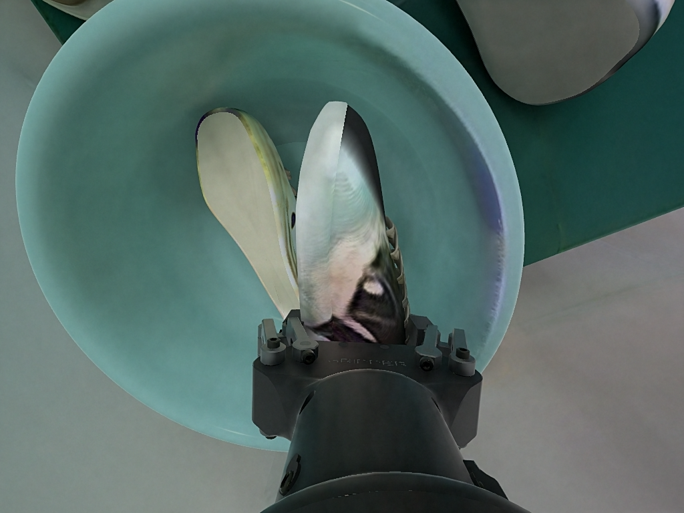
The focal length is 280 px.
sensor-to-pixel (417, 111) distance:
18.0 cm
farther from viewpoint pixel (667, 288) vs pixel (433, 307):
pixel (667, 288)
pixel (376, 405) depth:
7.0 cm
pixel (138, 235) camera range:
27.4 cm
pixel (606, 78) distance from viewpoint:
19.0 cm
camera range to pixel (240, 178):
25.2 cm
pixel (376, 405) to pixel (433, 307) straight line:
23.0 cm
